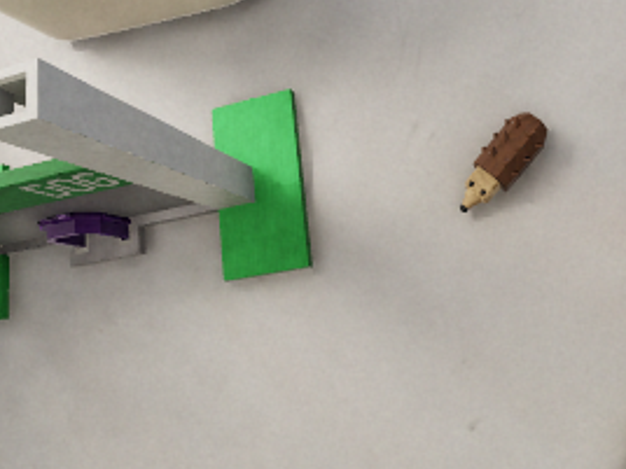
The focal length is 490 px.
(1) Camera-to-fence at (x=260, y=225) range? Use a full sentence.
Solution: From the lens, the fence at (x=260, y=225) is about 35cm away.
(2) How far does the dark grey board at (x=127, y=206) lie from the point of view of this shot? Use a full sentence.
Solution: As far as I can tell, the dark grey board at (x=127, y=206) is 37cm from the camera.
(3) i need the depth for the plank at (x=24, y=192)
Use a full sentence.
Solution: The plank at (x=24, y=192) sits 32cm from the camera.
